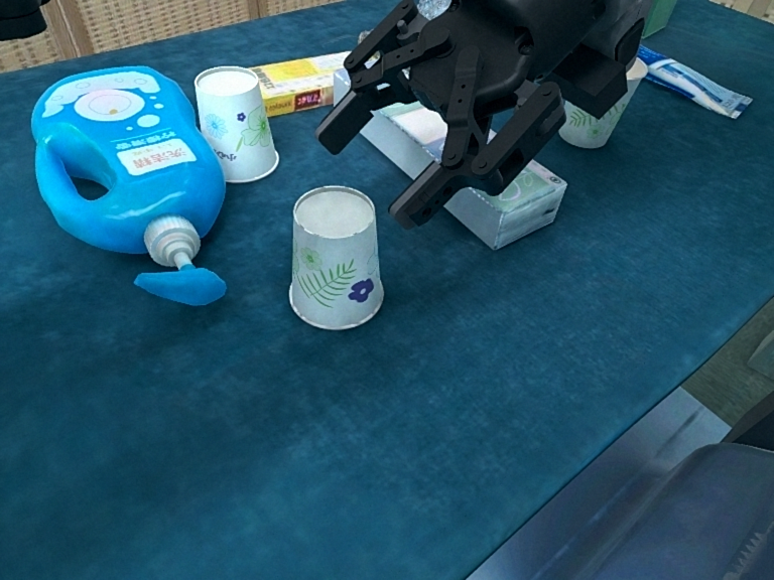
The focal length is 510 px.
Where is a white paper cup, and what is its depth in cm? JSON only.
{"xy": [319, 274], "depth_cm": 33.4}
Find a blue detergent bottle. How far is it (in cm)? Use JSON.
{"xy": [163, 150], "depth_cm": 39.9}
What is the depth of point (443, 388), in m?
0.341
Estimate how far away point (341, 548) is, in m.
0.272
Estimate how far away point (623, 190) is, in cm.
50.2
